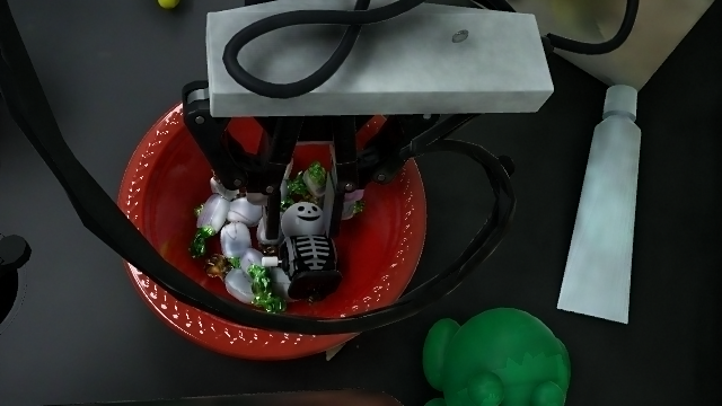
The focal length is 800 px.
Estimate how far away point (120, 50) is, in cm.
54.6
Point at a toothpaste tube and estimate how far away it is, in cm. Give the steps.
Pixel: (589, 272)
Endpoints: (592, 316), (635, 107)
Apparent size = √((635 − 592)² + (316 − 107)²) = 213 px
Real size ≈ 14.5 cm
Depth = focal length × real size / apparent size = 800 × 14.5 / 213 = 54.5 cm
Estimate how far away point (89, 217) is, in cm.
20.1
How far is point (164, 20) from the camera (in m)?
0.557
